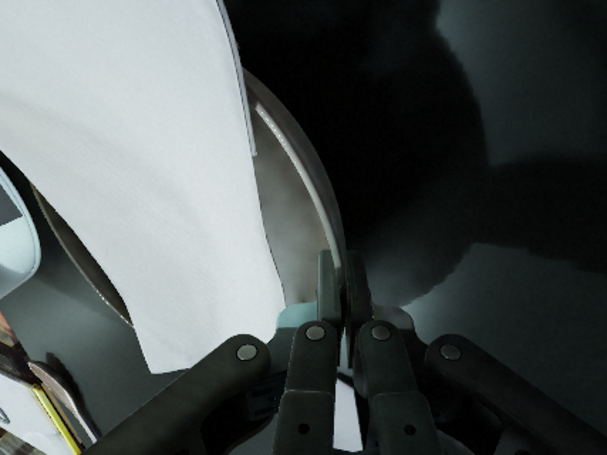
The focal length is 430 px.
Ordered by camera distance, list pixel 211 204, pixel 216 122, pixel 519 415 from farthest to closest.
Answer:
pixel 211 204 → pixel 216 122 → pixel 519 415

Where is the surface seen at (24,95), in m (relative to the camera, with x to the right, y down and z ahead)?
(-0.104, -0.049, 0.164)

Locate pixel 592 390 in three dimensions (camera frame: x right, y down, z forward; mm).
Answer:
(126, 71, 181)

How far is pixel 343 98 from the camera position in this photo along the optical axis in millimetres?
173

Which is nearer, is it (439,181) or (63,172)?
(439,181)

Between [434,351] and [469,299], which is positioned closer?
[434,351]

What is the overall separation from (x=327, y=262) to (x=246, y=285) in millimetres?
52

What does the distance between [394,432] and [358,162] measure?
0.120 m

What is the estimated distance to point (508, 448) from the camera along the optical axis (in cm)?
9.8

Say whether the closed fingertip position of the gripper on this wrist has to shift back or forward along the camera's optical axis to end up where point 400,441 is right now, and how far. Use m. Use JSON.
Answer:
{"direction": "back", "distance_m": 0.075}

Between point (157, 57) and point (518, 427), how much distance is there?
0.426 feet

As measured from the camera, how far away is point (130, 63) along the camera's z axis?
5.04 inches

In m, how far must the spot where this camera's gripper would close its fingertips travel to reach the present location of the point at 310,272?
0.041

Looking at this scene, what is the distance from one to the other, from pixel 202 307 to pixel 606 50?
187 millimetres

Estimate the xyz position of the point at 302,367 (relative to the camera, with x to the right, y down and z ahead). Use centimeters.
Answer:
(0.0, 3.4, 10.5)

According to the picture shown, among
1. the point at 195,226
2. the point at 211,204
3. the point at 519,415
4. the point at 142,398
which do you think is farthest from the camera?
the point at 142,398

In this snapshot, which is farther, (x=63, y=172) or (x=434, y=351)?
(x=63, y=172)

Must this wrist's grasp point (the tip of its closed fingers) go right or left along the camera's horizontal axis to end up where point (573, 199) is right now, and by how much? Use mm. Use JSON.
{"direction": "right", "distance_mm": 82}

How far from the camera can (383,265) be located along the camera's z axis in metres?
0.205

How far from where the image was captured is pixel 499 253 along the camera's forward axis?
172mm

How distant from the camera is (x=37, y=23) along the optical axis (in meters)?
0.131

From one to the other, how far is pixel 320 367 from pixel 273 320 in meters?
0.083

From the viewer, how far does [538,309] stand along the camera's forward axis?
0.575 feet

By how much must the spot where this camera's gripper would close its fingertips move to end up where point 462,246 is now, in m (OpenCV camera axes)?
(0.054, -0.007, 0.019)

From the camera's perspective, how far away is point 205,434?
116 mm

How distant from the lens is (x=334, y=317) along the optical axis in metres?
0.123

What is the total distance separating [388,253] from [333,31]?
3.90 inches
